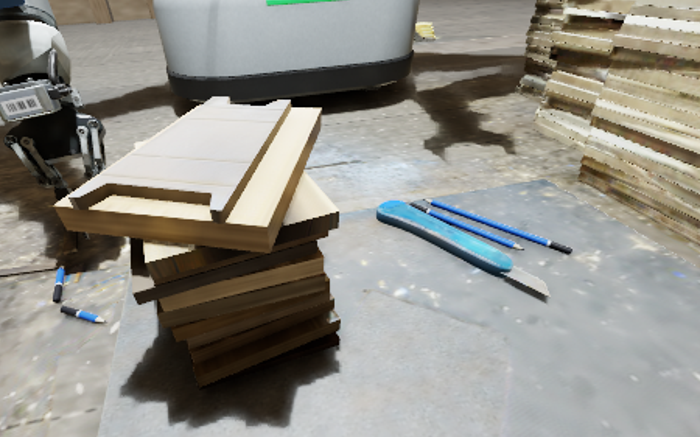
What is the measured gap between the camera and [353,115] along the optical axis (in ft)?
2.68

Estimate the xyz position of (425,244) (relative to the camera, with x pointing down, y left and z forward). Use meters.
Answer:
(0.031, -0.077, 0.403)

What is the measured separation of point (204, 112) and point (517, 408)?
0.31 meters

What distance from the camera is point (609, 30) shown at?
2.052 ft

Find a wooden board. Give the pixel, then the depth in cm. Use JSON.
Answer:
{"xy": [248, 229], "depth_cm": 16.3}

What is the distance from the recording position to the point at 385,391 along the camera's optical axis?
25.5cm

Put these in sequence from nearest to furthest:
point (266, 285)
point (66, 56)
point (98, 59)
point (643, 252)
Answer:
point (266, 285)
point (66, 56)
point (643, 252)
point (98, 59)

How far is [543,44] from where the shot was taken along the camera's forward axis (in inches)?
33.74

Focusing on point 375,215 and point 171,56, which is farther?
point 171,56

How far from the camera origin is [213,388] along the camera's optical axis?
0.24 metres

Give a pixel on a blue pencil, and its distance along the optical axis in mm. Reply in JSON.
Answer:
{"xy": [489, 221], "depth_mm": 436}

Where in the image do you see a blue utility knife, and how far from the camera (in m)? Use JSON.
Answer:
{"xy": [403, 213], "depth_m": 0.424}

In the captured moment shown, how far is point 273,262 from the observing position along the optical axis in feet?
0.68

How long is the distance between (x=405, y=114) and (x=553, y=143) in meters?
0.29

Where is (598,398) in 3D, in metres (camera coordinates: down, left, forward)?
(0.129, -0.170, 0.270)

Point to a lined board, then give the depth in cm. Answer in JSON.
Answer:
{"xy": [212, 153], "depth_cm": 20.5}

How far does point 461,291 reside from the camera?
1.139ft

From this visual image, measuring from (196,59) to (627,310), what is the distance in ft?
2.43

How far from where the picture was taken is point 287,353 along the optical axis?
0.859 feet

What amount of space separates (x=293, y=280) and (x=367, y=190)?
0.34 m

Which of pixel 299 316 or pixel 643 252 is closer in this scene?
pixel 299 316
